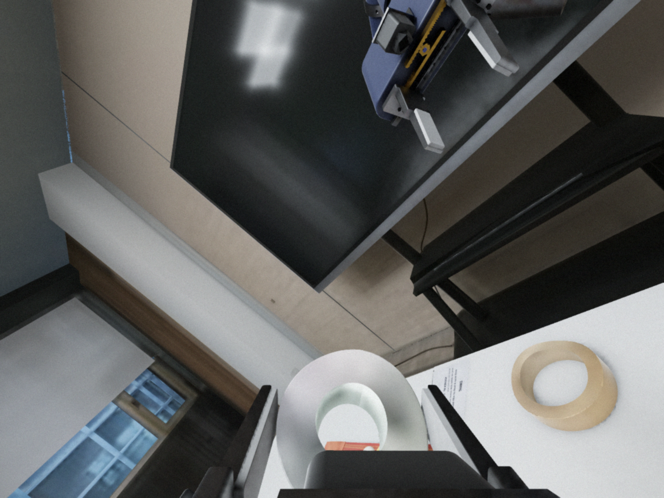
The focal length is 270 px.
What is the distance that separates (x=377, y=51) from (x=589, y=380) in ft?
1.393

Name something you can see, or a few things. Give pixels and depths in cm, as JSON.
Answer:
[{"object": "tan tape roll", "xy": [605, 388], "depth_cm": 27.1}, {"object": "white tape roll", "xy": [306, 393], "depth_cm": 12.7}]

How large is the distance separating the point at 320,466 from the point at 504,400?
1.464 feet

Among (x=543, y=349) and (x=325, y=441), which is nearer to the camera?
(x=543, y=349)

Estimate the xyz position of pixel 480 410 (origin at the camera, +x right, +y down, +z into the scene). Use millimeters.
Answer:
(214, 233, 388)

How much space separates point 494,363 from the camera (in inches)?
16.63

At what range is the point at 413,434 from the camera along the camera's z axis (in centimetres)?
11.5

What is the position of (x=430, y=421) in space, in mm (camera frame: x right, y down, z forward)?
(42, 73, 114)

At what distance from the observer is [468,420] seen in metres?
0.392

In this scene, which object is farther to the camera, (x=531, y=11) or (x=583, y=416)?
(x=531, y=11)

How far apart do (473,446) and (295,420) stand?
7.0 cm

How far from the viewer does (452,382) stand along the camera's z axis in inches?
18.25

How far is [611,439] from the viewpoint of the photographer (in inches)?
10.09

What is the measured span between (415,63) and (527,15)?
0.588 feet

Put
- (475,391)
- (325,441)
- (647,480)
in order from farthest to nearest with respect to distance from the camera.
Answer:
(325,441)
(475,391)
(647,480)

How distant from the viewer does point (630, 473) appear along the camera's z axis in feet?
0.762

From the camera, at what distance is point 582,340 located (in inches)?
13.39

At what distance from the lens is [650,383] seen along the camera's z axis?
261 mm
